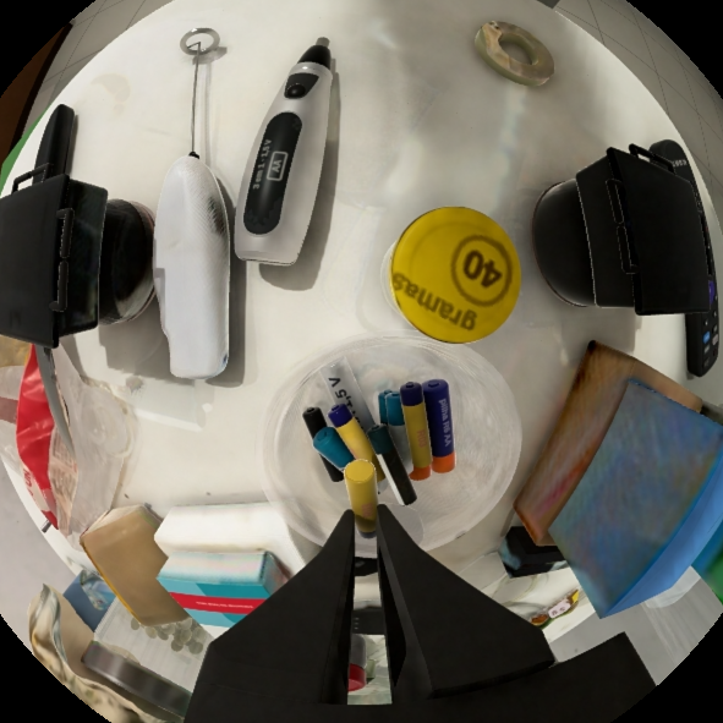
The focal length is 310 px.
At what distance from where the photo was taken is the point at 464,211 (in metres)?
0.080

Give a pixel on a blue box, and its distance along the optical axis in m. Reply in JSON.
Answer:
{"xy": [640, 547], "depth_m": 0.068}

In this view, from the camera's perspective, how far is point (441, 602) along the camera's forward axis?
0.041 m

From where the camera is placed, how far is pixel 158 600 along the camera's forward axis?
0.404ft

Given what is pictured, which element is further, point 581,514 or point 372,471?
point 581,514

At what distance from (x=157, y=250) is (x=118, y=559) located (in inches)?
7.46

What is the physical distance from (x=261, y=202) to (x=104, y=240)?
7.7cm

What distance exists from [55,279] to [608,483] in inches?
9.14

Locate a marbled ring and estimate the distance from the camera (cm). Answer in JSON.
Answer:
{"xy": [535, 74], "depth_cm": 9.6}

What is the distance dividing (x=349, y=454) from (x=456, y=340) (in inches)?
2.95

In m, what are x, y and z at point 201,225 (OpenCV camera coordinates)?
(-0.064, -0.054, 0.102)

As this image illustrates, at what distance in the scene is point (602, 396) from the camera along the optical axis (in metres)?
0.122

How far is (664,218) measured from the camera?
6.4 cm

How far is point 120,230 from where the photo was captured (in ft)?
0.325

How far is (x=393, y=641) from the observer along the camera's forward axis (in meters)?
0.062

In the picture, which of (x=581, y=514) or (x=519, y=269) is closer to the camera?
(x=519, y=269)

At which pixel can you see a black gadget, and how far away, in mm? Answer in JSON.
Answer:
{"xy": [615, 245], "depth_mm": 77}

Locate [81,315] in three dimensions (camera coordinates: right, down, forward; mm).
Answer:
(-104, -17, 79)

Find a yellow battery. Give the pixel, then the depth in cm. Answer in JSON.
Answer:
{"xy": [361, 483], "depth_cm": 8.5}

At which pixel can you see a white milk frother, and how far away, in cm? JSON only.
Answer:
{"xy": [198, 339], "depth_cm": 11.3}

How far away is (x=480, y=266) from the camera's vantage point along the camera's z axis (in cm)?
8.5

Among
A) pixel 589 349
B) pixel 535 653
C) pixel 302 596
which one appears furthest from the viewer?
pixel 589 349
